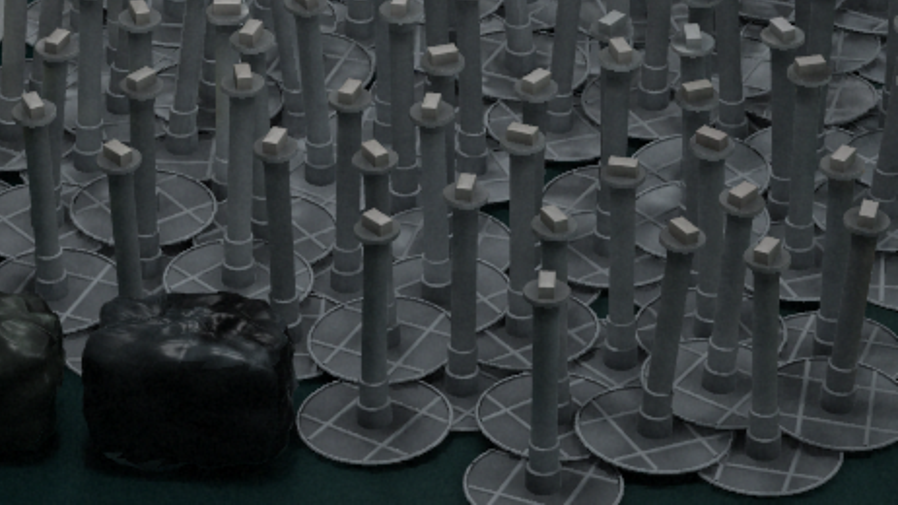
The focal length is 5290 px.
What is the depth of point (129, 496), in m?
3.18
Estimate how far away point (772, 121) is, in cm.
340.7
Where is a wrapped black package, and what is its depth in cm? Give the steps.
Location: (173, 404)
Opposite edges: (81, 380), (297, 380)
Span in pixels = 297 - 81 = 216 px
Actual span ~ 13.3 cm
Depth = focal length * actual span / span in pixels = 5290 * 13.3 / 216 = 325.7 cm
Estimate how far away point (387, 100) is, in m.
3.51
